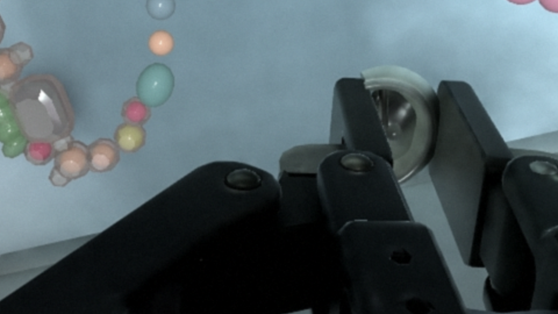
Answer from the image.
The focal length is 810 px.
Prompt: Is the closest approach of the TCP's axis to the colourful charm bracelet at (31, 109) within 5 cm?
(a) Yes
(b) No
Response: (b) No

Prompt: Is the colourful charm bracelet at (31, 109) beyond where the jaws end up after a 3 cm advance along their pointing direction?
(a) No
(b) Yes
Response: (b) Yes

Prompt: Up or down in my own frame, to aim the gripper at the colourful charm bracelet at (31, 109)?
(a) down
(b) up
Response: (a) down

